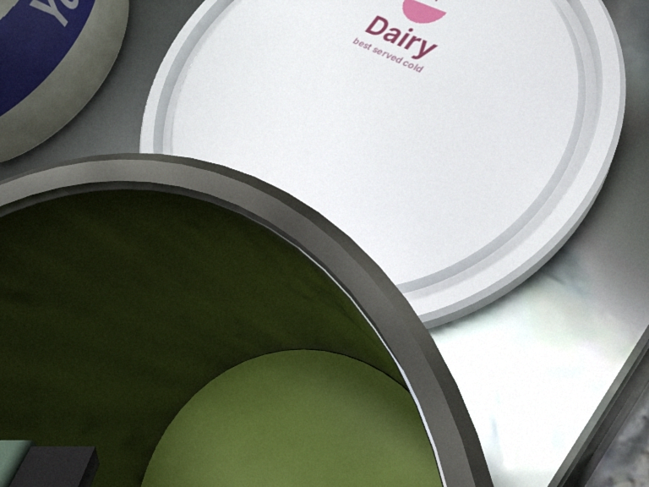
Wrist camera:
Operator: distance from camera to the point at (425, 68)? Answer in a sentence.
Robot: The point at (425, 68) sits 34.1 cm from the camera.
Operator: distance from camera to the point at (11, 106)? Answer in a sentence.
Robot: The point at (11, 106) sits 38.3 cm from the camera.
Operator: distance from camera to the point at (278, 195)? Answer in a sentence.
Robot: The point at (278, 195) sits 13.7 cm from the camera.
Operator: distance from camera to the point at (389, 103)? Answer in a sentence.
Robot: The point at (389, 103) sits 33.9 cm from the camera.
